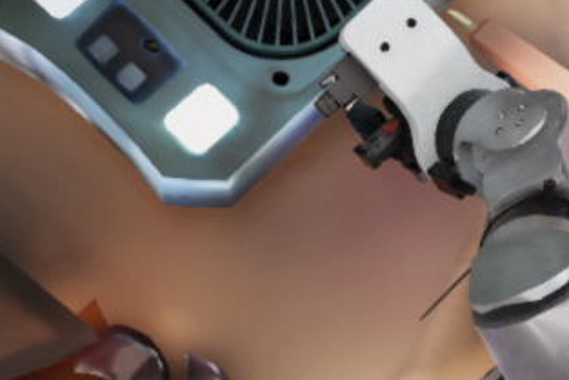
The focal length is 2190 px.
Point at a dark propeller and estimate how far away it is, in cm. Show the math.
Position in the image: (115, 357)
Endpoints: (78, 352), (161, 352)
Size in pixels = 161 - 78 = 83 px
Actual size ~ 4.7 cm
Depth = focal length * actual size / size in pixels = 2190 * 4.7 / 83 = 124.0 cm
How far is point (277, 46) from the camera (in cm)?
126.2
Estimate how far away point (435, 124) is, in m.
1.172
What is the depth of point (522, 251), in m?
0.968
